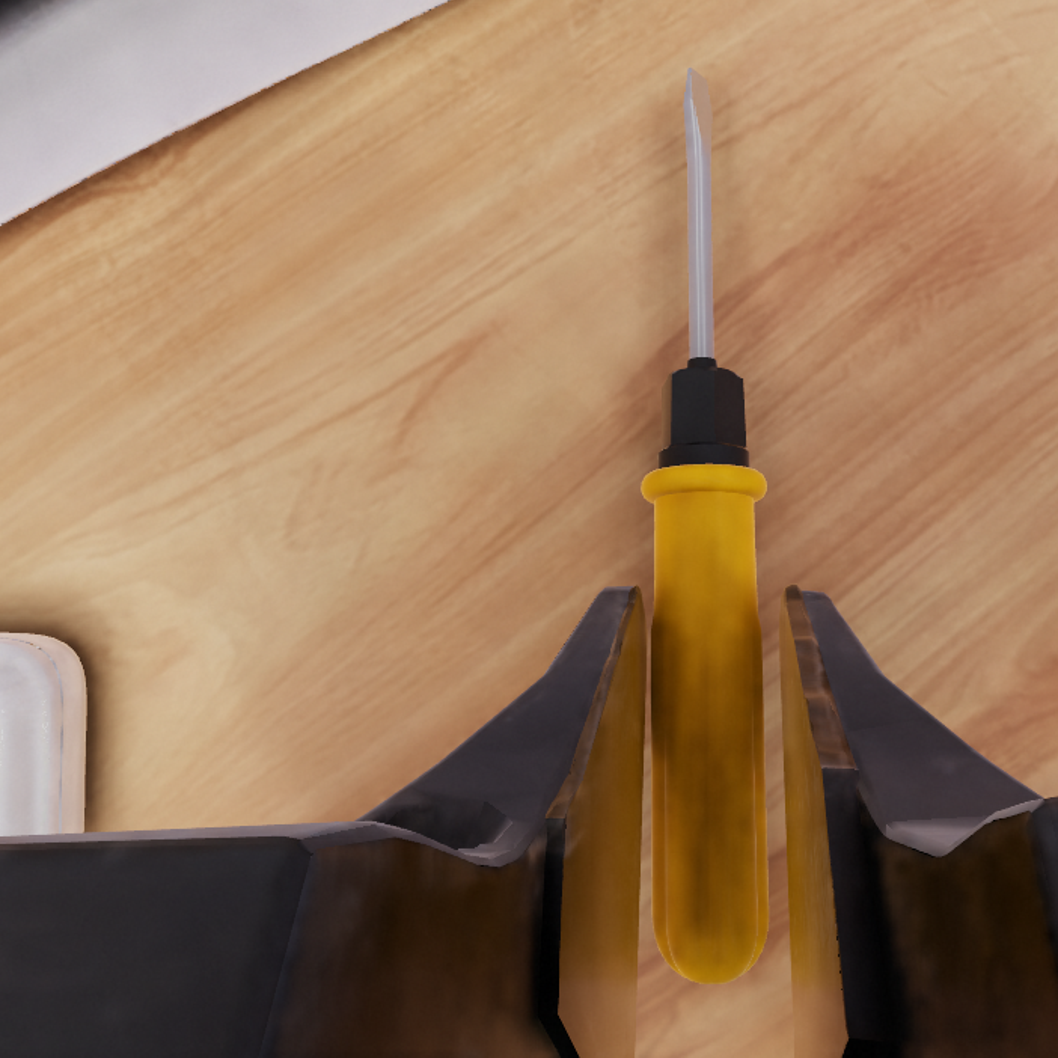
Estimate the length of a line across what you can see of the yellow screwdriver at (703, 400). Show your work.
Physical span ~ 14.1 cm
Edge pixels: (702, 75), (705, 984)
Span in the image = sqrt((705 - 702)**2 + (984 - 75)**2) = 909 px
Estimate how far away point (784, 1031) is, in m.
0.19
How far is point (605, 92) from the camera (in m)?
0.19
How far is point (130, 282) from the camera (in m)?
0.19
